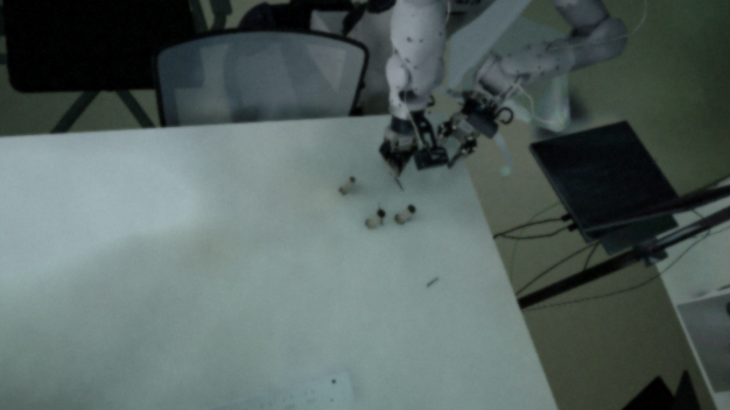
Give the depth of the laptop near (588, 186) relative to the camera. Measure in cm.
The range from the camera to the laptop near (588, 186) is 127.2 centimeters.
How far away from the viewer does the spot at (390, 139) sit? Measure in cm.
From the lens, the spot at (390, 139) is about 116.2 centimeters away.
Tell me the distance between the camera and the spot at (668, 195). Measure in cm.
From the lens, the spot at (668, 195) is about 135.9 centimeters away.
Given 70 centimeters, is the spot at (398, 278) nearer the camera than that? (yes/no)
No.
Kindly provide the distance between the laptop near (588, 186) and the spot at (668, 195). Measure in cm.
Straight-line distance, the laptop near (588, 186) to the spot at (668, 195): 25.1 centimeters.
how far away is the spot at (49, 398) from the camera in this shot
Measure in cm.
The camera is separated from the spot at (49, 398) by 88.4 centimeters.
